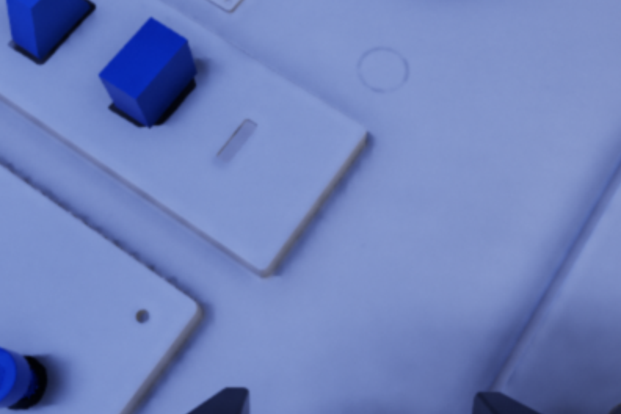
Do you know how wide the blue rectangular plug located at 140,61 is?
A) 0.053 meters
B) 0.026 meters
B) 0.026 meters
